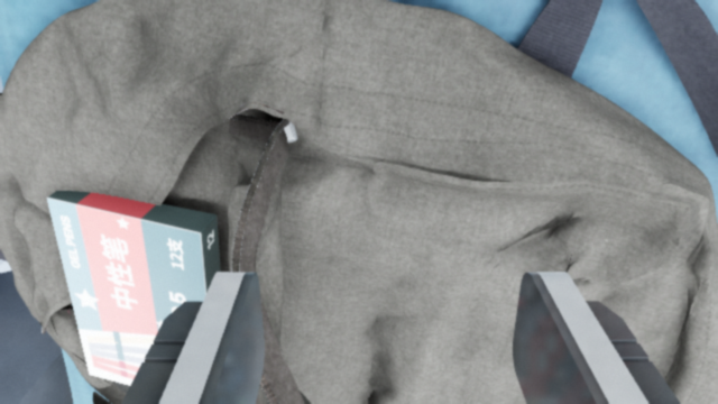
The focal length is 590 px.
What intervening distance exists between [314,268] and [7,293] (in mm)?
517

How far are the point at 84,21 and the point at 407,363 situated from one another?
0.826ft

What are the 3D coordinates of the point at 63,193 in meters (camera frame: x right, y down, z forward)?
(-0.172, -0.005, 0.343)

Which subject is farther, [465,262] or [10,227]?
[10,227]

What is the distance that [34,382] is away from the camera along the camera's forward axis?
57.0 centimetres

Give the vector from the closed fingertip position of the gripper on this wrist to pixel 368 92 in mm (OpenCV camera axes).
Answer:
(-1, -73, 167)

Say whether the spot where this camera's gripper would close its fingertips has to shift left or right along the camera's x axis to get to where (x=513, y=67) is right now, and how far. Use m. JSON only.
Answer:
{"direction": "right", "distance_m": 0.061}

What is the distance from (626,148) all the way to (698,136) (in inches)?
2.26

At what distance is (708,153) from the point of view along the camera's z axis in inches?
11.25

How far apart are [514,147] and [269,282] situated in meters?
0.12

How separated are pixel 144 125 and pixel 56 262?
0.14 metres

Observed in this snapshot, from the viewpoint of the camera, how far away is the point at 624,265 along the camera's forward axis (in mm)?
290

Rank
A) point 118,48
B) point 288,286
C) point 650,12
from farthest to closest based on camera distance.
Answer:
point 288,286, point 118,48, point 650,12

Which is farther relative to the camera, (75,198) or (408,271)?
(75,198)

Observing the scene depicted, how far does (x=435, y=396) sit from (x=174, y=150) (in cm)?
21.0

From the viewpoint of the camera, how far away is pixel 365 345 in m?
0.36

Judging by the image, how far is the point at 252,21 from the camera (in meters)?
0.27

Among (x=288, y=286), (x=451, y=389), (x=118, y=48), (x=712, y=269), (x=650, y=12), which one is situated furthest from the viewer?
(x=451, y=389)

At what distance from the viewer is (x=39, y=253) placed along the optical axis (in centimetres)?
37.7

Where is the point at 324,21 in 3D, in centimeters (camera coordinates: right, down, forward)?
(-1.6, -8.2, 26.8)

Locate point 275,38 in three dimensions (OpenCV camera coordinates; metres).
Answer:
(-0.038, -0.074, 0.267)

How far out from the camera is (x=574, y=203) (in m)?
0.28

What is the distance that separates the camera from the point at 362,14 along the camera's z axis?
0.862 ft

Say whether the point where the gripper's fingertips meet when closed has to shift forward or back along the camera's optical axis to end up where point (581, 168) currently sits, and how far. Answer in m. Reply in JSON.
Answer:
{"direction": "forward", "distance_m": 0.154}

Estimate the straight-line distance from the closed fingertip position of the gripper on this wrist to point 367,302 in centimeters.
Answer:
23.7

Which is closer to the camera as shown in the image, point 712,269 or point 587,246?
point 712,269

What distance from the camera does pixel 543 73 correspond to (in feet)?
0.84
